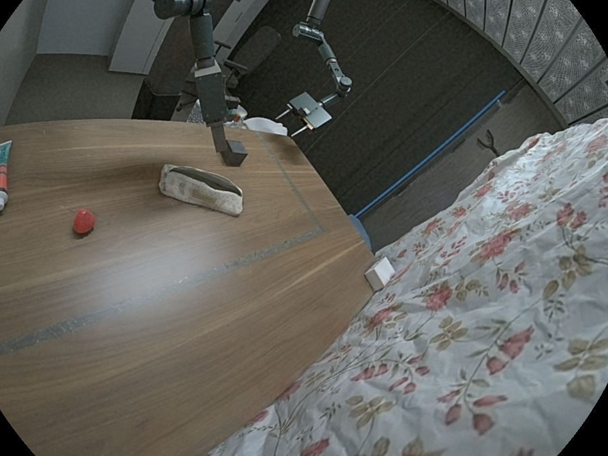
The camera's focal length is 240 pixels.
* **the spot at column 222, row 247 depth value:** 49.0 cm
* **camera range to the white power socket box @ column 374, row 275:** 76.4 cm
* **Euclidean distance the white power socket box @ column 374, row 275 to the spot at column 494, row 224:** 45.6 cm
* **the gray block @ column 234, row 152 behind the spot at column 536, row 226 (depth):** 40.8 cm
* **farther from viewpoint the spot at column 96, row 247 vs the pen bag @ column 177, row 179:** The pen bag @ column 177, row 179
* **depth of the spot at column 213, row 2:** 49.6 cm
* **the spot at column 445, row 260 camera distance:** 40.0 cm
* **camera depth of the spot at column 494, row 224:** 35.8 cm
